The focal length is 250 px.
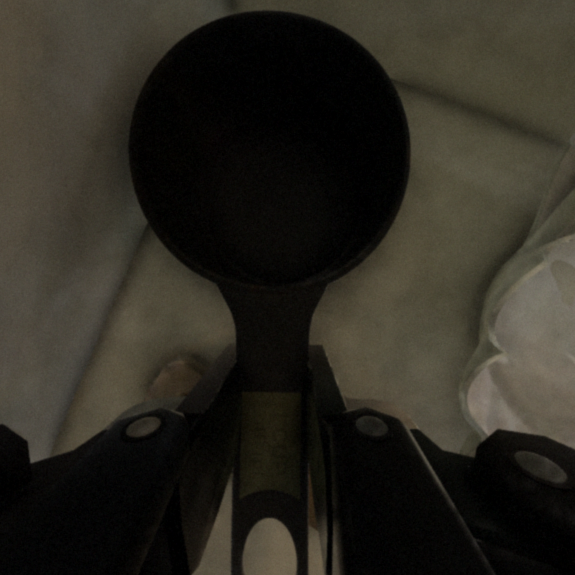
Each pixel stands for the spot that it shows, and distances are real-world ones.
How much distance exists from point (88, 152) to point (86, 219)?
0.071 ft

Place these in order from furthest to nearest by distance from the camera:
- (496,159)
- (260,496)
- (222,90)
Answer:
(496,159), (222,90), (260,496)

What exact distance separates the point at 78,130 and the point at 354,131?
90mm

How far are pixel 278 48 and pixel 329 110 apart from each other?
0.088 feet

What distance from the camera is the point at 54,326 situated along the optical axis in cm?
9.2

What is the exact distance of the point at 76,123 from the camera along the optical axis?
2.76 inches

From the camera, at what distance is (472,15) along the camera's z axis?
79mm

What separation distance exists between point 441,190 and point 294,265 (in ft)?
0.254

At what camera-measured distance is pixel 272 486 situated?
64 mm

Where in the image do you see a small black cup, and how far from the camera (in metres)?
(264, 173), 0.108 metres

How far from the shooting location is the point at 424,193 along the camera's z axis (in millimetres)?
112

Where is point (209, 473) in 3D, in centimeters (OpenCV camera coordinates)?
(-1.3, 3.2, 4.5)

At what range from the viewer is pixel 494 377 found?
0.107 metres

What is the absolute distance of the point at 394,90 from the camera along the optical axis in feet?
0.224

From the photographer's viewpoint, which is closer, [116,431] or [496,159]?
[116,431]

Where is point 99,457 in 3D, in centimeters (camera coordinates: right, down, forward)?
(-2.3, 2.0, 3.2)

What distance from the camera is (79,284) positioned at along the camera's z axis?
0.311 feet
